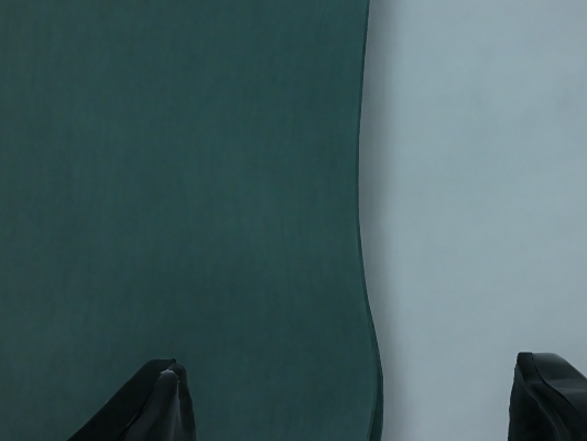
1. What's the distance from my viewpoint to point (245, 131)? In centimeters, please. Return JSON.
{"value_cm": 14.9}
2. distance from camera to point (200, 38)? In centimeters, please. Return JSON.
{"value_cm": 14.7}
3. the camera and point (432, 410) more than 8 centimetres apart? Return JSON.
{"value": true}
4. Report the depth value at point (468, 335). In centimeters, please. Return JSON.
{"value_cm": 16.6}
